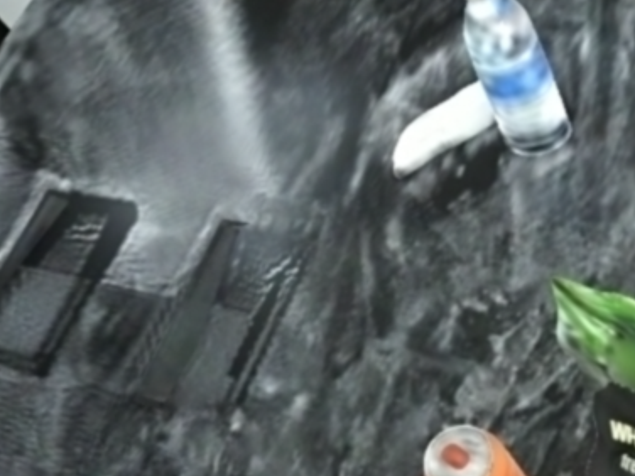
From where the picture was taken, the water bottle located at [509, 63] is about 1.055m away.
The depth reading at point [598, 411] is 0.826m.
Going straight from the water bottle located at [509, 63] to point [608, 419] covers 0.376m.
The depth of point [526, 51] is 1.053m.
